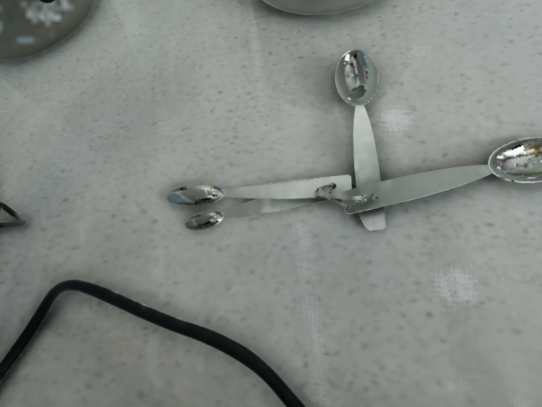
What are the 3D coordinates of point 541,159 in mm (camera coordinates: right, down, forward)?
(162, -27, 226)

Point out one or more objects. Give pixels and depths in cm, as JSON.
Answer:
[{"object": "silver measuring spoons", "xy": [533, 154], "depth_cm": 22.7}]

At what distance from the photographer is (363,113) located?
253 millimetres

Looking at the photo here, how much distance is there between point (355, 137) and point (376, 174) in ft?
0.101

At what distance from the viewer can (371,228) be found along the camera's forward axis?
0.734ft

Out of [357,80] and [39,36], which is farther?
[39,36]

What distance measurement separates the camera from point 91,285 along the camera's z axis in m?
0.206

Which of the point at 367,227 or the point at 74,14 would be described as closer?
the point at 367,227

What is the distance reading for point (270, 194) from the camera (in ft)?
0.803

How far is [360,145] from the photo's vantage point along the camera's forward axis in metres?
0.243

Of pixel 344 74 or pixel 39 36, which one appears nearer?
pixel 344 74

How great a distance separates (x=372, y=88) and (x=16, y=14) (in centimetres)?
32.7

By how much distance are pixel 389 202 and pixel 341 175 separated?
0.037 meters

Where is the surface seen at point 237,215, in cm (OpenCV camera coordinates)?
(-2.2, 0.8, 24.4)

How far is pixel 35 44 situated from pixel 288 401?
1.298ft

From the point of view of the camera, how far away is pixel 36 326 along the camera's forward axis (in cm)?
22.9

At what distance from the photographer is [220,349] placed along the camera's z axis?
0.174 m

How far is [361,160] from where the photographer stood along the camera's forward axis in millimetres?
238
